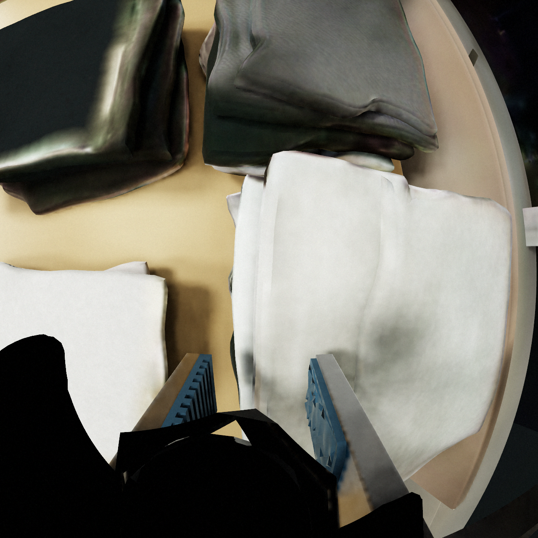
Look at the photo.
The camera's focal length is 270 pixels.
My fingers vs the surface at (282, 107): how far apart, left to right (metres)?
0.011 m to the right

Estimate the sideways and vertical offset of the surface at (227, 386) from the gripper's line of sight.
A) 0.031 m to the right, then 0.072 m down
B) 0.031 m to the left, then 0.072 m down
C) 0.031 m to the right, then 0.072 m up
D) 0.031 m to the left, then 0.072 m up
B)

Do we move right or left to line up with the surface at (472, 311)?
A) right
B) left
A)

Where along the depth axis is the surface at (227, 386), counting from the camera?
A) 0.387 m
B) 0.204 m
B)

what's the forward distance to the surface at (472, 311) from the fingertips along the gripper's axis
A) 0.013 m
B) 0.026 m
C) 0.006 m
B)

